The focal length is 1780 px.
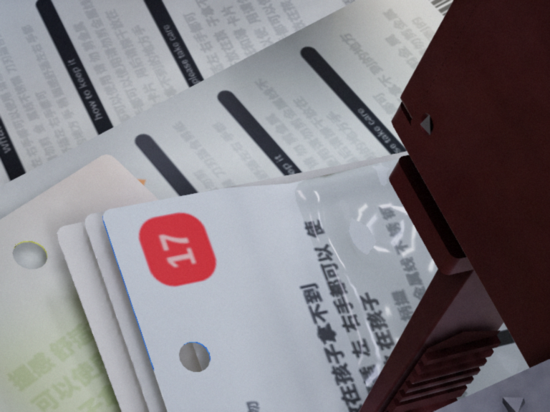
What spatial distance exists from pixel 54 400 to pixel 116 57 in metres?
0.149

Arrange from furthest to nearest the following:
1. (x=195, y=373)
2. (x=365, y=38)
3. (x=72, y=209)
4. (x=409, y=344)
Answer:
(x=365, y=38)
(x=72, y=209)
(x=195, y=373)
(x=409, y=344)

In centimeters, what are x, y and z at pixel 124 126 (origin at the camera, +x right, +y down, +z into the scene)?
(-4.2, -2.2, 50.0)

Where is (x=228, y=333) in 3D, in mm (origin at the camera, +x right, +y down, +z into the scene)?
(-11, 31, 435)

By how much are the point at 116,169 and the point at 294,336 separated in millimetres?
80

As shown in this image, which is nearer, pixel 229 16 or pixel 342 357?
pixel 342 357

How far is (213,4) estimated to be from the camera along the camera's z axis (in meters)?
0.565

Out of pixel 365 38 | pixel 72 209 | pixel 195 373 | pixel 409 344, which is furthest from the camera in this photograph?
pixel 365 38

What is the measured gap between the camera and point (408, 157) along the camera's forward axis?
0.375 meters

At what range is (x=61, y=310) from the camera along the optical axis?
45.5 cm

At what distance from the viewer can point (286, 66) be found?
1.718 feet

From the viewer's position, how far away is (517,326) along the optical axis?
34.0 cm

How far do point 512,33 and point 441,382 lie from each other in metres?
0.108

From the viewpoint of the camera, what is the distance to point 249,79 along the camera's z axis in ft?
1.700

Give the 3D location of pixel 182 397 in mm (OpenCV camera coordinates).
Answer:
(-22, 46, 424)

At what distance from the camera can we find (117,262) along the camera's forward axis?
1.424 feet

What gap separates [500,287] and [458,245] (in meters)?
0.023

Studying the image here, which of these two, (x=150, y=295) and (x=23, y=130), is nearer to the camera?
(x=150, y=295)

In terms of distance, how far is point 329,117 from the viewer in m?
0.517

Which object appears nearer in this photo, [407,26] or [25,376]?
[25,376]

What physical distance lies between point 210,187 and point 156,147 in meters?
0.019

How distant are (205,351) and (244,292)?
18 mm

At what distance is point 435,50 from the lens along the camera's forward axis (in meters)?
0.349
